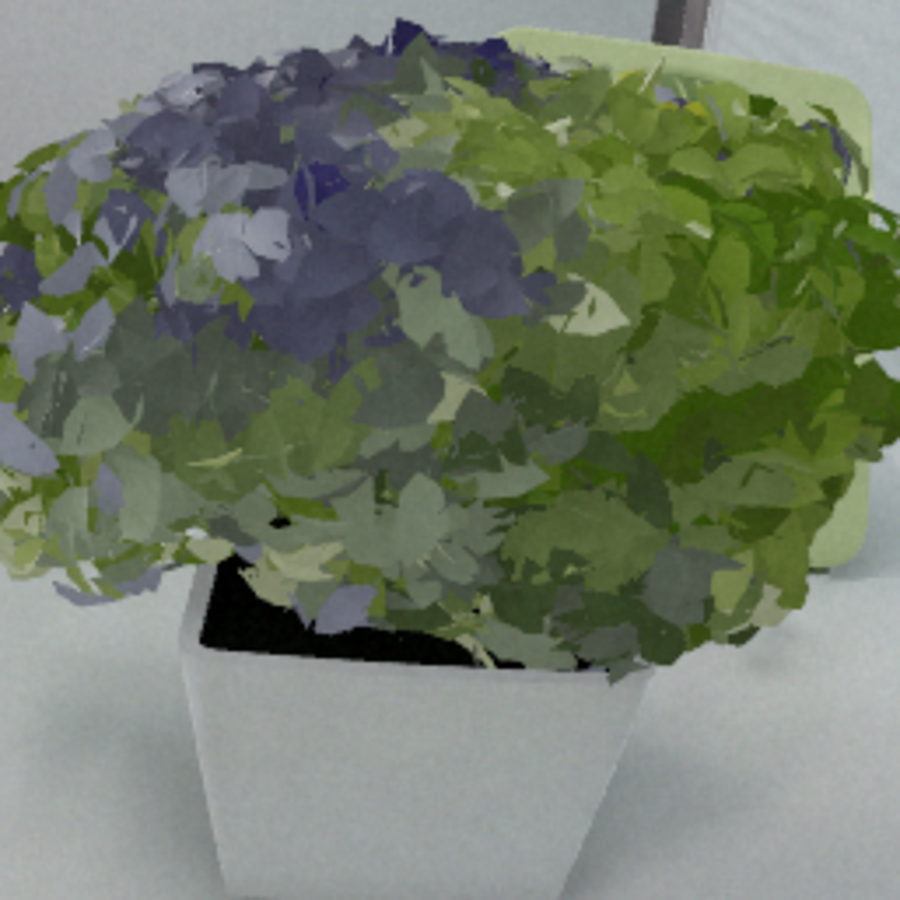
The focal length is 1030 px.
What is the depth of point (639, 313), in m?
0.127
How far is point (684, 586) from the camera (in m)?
0.145
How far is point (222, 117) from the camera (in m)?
0.145
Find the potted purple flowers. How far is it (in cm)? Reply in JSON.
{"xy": [457, 306], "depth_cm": 12.6}
